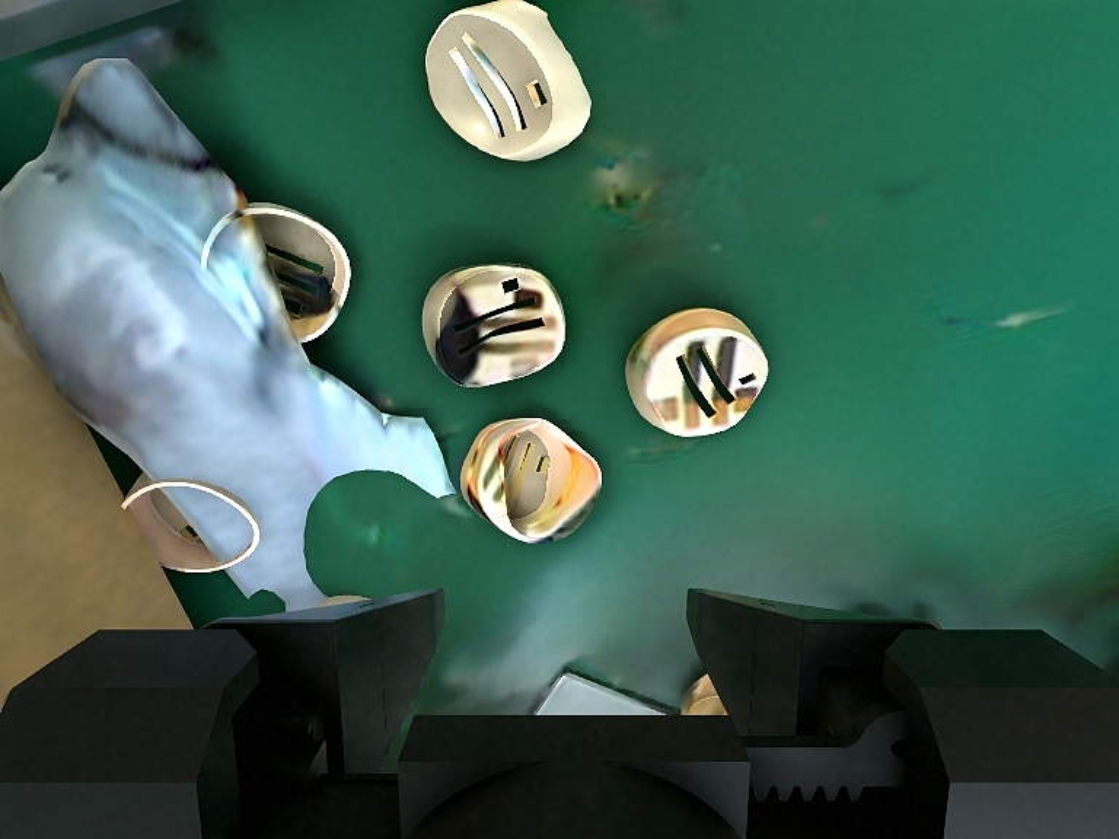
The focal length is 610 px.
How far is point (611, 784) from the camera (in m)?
0.080
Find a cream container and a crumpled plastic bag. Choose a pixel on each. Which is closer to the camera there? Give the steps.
Cream container: pixel (663, 377), depth ≈ 26.2 cm
Crumpled plastic bag: pixel (153, 310), depth ≈ 22.7 cm
Compare the depths: 22.7 < 26.2
Closer: crumpled plastic bag
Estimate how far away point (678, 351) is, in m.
0.256
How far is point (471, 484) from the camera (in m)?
0.290
